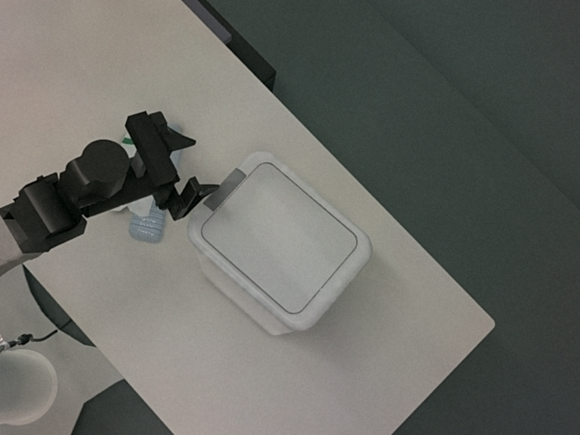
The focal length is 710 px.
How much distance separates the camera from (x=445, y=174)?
2.293 metres

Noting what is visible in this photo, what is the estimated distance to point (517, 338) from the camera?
2193 mm

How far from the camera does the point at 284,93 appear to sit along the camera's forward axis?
229.9 centimetres

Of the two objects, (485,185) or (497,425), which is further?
(485,185)

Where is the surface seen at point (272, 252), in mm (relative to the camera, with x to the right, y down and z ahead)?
(-26, 52, 1053)

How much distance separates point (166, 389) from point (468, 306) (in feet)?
1.998

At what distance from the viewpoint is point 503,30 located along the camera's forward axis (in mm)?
2439

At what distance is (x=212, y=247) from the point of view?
104.5cm

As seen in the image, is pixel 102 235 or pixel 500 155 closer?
pixel 102 235

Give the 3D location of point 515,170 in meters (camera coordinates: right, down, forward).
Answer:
(0.725, -0.152, 2.322)

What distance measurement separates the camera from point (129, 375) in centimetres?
132.4

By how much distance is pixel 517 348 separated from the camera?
2.186m

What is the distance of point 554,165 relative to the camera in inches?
92.21

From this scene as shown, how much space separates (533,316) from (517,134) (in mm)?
591

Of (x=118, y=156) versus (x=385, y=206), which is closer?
(x=118, y=156)

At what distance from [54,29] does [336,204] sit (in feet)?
2.261

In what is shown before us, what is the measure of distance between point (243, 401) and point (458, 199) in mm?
1198
